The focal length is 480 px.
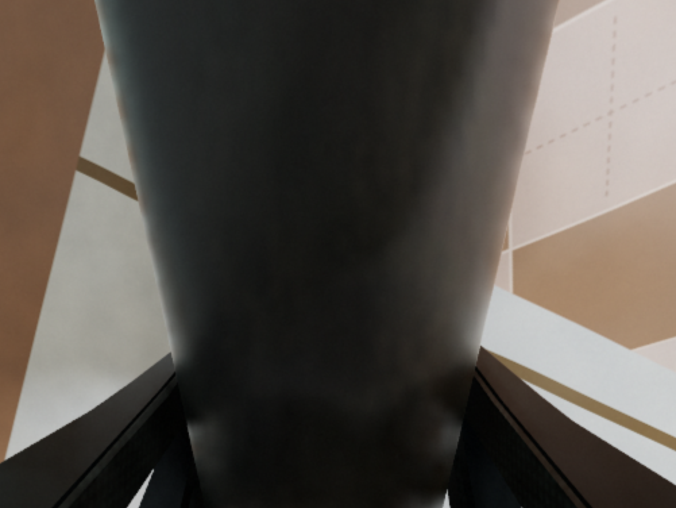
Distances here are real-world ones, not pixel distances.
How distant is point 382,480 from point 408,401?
1.5 cm

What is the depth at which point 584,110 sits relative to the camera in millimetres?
120

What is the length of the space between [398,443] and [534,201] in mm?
90

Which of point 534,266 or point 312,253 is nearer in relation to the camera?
point 312,253

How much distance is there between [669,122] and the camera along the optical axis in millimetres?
121

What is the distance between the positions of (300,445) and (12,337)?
0.501ft

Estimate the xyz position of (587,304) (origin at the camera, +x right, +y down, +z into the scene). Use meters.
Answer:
(0.075, 0.015, 0.145)

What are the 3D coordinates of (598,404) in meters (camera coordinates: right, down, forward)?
(0.086, 0.049, 0.160)

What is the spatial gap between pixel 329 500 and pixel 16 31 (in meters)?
0.137

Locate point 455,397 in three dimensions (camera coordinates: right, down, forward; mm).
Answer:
(17, 21, 69)

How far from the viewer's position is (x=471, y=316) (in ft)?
0.200

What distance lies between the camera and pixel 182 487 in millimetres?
86

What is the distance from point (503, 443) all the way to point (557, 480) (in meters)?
0.014

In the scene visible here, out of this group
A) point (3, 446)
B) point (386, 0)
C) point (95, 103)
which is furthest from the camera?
point (3, 446)

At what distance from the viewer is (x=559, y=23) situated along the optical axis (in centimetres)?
11.3

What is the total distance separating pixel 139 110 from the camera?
4.5 centimetres

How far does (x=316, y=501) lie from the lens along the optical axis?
67 mm

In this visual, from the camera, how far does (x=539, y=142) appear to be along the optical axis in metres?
0.124

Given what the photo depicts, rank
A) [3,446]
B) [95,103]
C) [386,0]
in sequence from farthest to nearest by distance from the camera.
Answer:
[3,446]
[95,103]
[386,0]

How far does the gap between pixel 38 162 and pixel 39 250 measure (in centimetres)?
3.0

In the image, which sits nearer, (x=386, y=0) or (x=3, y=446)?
(x=386, y=0)

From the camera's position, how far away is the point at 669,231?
0.434 feet
